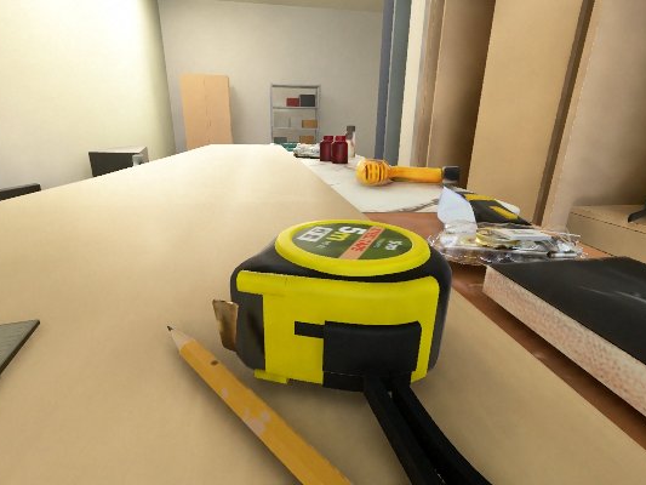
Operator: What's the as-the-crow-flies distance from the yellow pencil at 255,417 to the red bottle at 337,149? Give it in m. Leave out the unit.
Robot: 1.037
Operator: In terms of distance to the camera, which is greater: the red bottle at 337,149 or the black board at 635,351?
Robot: red bottle
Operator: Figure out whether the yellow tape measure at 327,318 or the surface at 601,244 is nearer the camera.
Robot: yellow tape measure at 327,318
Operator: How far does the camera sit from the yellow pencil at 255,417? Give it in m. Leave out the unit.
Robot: 0.087
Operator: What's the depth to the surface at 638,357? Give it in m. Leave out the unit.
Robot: 0.127
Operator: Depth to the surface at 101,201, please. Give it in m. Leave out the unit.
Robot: 0.368
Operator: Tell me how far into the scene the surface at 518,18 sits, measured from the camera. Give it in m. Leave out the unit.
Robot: 1.148
